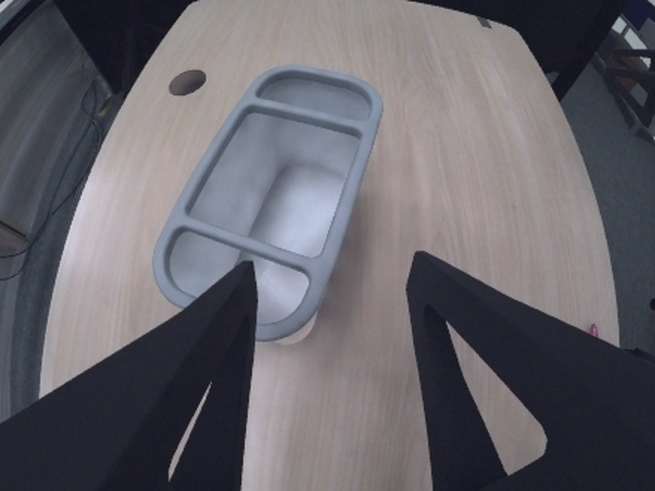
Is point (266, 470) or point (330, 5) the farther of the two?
point (330, 5)

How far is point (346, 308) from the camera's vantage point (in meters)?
0.228

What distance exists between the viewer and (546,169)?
0.937ft

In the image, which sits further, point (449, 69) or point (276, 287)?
point (449, 69)

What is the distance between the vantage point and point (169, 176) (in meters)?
0.262

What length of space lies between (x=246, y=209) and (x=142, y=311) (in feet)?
0.404

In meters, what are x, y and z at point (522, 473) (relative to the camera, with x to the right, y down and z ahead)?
(0.030, 0.033, 0.031)

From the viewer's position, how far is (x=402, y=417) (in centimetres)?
20.1

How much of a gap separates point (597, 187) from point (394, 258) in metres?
1.510

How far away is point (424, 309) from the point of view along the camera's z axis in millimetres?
74

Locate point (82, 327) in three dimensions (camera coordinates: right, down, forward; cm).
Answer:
(-21.7, 7.5, 20.9)

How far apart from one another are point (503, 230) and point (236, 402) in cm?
27.2

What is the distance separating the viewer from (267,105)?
15.2 cm

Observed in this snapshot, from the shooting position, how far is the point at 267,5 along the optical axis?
37.8 cm

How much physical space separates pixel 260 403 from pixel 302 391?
0.032m

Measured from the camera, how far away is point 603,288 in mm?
240

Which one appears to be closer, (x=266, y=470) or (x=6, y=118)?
(x=266, y=470)
